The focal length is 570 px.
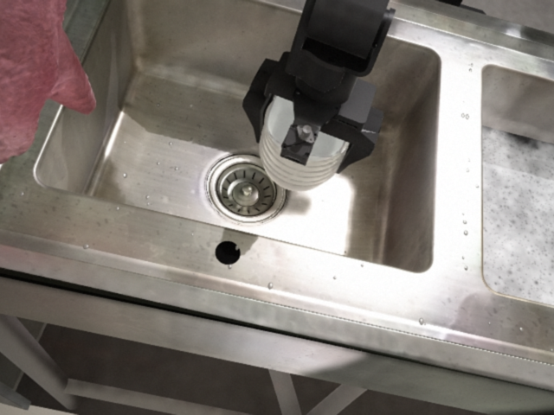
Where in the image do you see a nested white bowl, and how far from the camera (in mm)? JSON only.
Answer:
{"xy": [274, 172], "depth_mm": 607}

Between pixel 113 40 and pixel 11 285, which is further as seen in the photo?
pixel 113 40

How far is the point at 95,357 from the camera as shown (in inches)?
46.63

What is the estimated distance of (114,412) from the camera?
1.143 metres

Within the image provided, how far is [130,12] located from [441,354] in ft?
1.885

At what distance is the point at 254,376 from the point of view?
1216 mm

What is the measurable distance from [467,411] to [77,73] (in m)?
1.172

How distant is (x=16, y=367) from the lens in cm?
101.5

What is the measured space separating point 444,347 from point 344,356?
2.81 inches

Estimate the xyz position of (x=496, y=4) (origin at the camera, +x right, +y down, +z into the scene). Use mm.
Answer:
(740, -684, 1891)

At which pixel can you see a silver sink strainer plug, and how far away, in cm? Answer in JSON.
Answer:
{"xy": [254, 196], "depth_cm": 80.1}

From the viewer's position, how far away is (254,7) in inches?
27.49

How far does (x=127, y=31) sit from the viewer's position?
75.2 cm

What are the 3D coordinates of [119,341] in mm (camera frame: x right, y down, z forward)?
(-329, 281, 1207)

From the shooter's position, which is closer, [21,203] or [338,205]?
[21,203]

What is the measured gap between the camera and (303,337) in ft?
1.261

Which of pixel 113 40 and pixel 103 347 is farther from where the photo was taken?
pixel 103 347

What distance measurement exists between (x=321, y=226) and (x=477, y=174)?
0.229 m

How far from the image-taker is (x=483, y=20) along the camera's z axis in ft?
2.389
